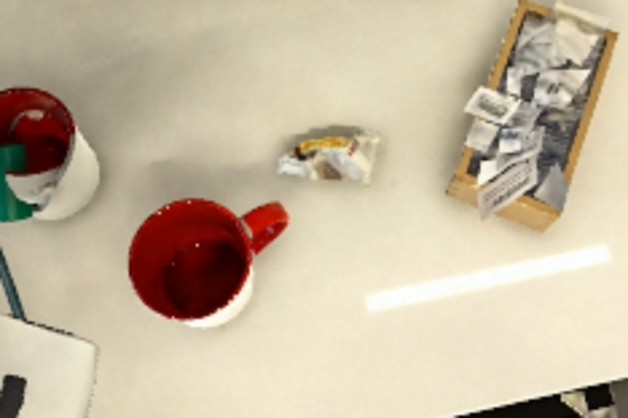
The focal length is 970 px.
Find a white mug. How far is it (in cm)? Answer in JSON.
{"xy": [197, 261], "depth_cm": 81.5}
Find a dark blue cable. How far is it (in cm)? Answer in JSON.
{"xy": [12, 298], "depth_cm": 74.1}
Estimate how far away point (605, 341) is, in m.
0.805
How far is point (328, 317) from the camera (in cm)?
80.8
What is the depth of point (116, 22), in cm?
89.4
